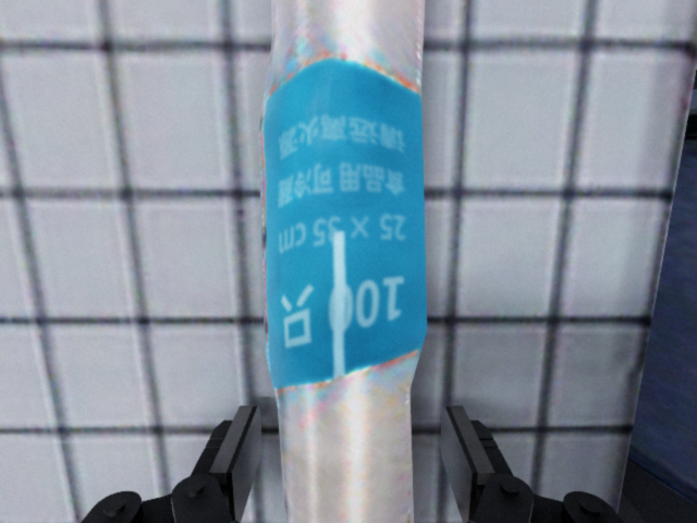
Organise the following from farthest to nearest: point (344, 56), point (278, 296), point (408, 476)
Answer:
1. point (408, 476)
2. point (278, 296)
3. point (344, 56)

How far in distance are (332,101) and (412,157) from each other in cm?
3.2

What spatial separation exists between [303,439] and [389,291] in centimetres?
5.4

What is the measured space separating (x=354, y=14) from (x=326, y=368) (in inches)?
3.59

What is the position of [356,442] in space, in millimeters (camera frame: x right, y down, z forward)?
(2, 55, 127)

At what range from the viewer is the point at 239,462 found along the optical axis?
12.7cm

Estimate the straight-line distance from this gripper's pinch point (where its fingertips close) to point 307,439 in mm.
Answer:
34

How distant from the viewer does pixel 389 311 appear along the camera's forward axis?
0.399ft

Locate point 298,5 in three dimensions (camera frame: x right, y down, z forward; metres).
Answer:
(-0.012, -0.062, 0.101)

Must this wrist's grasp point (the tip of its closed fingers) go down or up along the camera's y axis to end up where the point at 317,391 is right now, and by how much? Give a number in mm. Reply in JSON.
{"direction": "up", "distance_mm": 25}

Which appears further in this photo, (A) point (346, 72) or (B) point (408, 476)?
(B) point (408, 476)

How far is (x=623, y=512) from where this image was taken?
350mm

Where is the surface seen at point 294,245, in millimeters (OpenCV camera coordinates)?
(-15, -4, 113)

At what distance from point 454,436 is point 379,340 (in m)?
0.047

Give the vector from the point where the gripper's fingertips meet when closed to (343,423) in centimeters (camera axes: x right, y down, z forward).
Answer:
(-0.2, -1.5, -3.5)

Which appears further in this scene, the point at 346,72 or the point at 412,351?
the point at 412,351

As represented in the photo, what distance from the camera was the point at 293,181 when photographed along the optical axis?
109 millimetres

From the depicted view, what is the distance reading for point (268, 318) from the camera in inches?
5.22

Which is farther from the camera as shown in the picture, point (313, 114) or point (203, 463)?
point (203, 463)

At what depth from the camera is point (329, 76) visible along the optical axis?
0.100 metres

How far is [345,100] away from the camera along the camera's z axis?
0.335 ft

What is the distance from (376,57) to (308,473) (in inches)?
4.84

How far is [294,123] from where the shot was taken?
0.342 feet

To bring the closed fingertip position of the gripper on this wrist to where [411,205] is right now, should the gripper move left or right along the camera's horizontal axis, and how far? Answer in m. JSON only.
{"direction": "right", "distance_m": 0.018}

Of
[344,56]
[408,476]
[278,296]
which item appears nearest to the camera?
[344,56]

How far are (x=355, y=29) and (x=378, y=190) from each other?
0.039 meters

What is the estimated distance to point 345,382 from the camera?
0.121m
